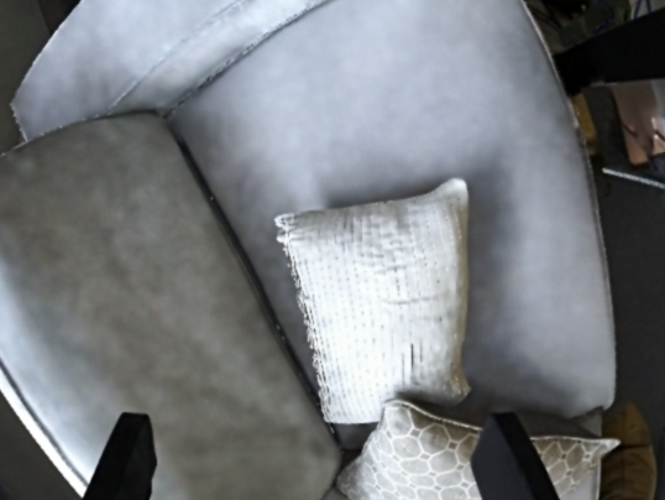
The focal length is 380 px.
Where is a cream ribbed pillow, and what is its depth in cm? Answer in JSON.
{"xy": [389, 293], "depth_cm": 46.7}
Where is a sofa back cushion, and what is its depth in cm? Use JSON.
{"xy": [165, 331], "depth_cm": 55.2}
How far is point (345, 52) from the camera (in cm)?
45.3
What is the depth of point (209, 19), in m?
0.409
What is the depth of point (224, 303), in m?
0.639
